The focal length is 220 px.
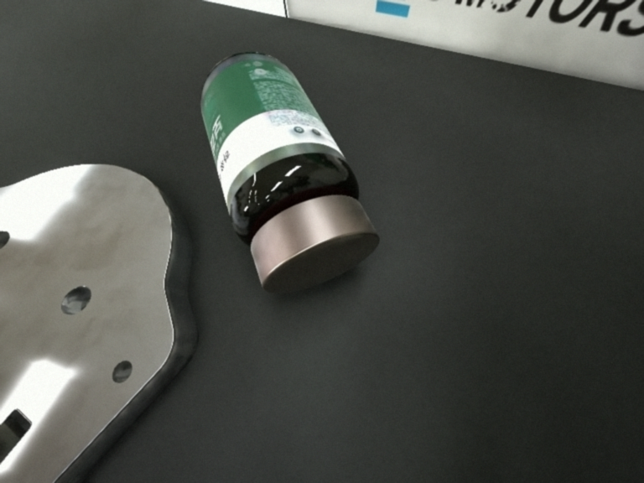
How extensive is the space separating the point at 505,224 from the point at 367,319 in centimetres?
10.7

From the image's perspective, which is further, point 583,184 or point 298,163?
point 583,184

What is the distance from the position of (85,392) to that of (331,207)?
0.128 meters

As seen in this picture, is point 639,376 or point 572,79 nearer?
point 639,376

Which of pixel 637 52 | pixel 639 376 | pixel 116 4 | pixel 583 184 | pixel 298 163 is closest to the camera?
pixel 298 163

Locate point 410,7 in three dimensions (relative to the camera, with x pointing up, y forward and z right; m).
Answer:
(0.227, 0.210, 0.086)

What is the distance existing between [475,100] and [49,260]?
312mm

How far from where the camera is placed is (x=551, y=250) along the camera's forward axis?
128mm

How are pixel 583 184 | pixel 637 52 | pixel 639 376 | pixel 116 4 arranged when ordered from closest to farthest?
pixel 639 376
pixel 583 184
pixel 637 52
pixel 116 4

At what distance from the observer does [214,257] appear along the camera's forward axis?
13.4 centimetres

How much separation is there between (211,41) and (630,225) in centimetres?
38.7

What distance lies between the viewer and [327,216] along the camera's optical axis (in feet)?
0.247

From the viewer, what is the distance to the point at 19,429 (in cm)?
8.8

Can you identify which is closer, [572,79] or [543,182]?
[543,182]

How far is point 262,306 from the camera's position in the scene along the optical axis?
12.1 centimetres

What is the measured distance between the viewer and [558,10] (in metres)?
0.170

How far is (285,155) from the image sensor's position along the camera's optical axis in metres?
0.080

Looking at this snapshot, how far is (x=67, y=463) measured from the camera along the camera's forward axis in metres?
0.081

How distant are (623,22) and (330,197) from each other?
27.8 cm

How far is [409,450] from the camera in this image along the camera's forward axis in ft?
0.309

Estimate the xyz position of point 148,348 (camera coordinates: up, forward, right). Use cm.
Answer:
(-4.8, 9.6, -7.8)

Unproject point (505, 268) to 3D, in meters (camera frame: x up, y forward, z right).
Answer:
(-0.016, 0.125, 0.106)

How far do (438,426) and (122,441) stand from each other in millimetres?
145
